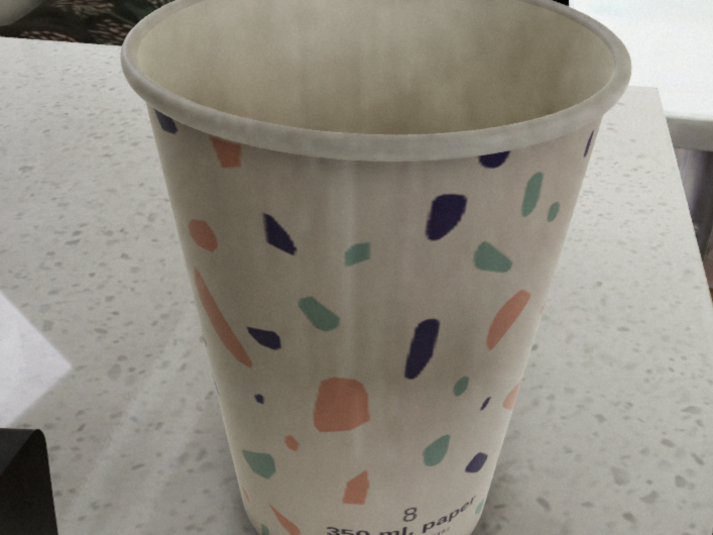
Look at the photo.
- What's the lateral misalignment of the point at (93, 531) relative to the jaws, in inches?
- 2.5in left.
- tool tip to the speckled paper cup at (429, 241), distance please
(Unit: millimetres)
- Approximately 31mm.
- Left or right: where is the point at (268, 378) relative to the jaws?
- Left.
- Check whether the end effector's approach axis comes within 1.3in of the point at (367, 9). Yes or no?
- No.
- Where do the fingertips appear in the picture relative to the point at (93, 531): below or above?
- Above.
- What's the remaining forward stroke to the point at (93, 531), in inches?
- Approximately 2.3in.
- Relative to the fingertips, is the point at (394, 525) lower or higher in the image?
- Lower.
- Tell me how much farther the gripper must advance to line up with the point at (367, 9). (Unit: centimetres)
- Approximately 9.2cm.
